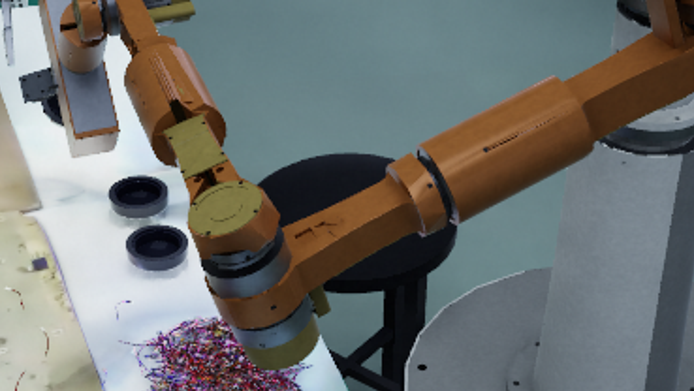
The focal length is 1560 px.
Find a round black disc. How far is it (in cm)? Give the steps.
Position in the image: (134, 202)
Endpoints: (109, 197), (169, 197)
Apparent size = 169 - 109 = 60 px
Real size ~ 6.3 cm
Depth = focal length * real size / apparent size = 1560 * 6.3 / 60 = 163.8 cm
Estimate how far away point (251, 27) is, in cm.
348.6
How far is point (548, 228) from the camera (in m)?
2.878
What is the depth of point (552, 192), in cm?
296.5
